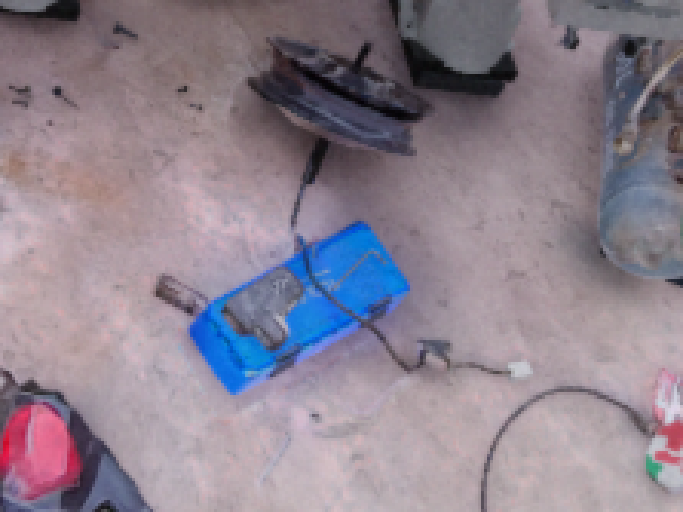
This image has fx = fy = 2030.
Q: Looking at this photo, what's the depth of the black tail light fairing seen at x=44, y=485? In meters, please.
A: ~2.34 m
Q: Kindly provide the distance between pixel x=635, y=249 and the blue tool case seen at x=222, y=341. In meters, please.
A: ~0.64 m
Q: please estimate depth for the wrapper seen at x=672, y=446
In meters, please.
A: ~2.78 m
Q: the camera and the blue tool case seen at x=222, y=341 less than 5 m apart? Answer yes or no.
A: yes
